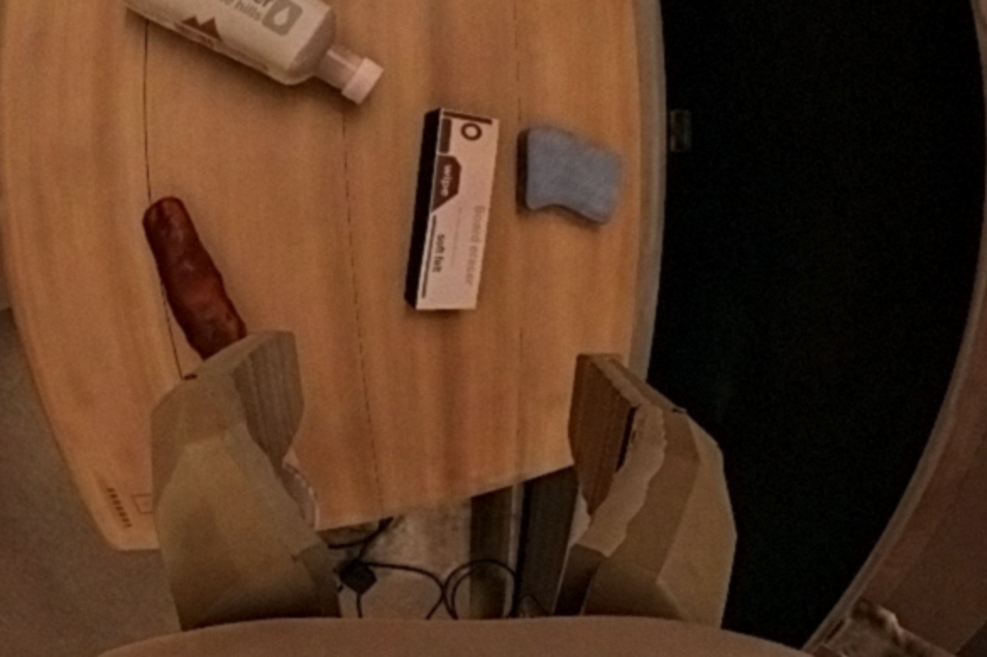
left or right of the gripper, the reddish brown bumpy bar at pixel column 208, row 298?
It's left for the reddish brown bumpy bar at pixel column 208, row 298.
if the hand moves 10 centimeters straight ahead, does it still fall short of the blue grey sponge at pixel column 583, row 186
yep
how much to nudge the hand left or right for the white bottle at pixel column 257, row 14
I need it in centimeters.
Estimate: 12.0 centimeters to the left.
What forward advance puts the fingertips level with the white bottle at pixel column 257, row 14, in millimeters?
Around 140 millimeters forward.
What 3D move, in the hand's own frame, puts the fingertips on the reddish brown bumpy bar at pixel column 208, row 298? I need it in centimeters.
In the end effector's own frame, reaching the reddish brown bumpy bar at pixel column 208, row 298 takes a move of 16.7 centimeters to the left, 1.5 centimeters down and 14.4 centimeters forward.
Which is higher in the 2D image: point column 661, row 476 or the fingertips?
The fingertips are higher in the 2D image.
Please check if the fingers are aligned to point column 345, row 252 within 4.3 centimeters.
nope
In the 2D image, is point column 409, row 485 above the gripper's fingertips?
Nope.
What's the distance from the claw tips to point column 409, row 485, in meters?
Estimated at 0.329 meters.
